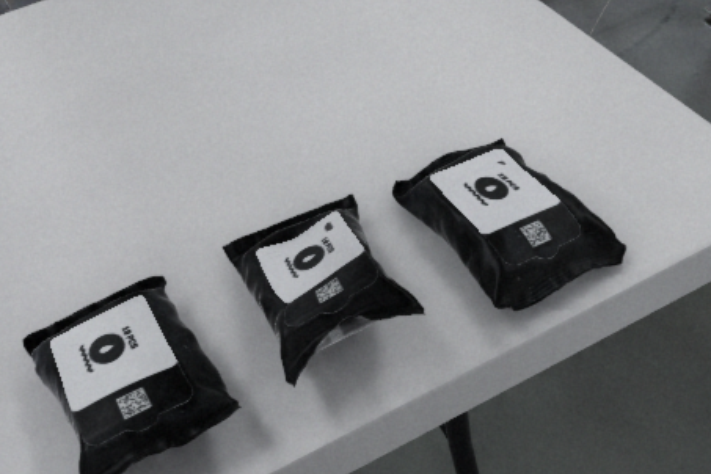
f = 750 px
The black packet located at (470, 204) less wide than 10 centimetres?
Answer:
yes
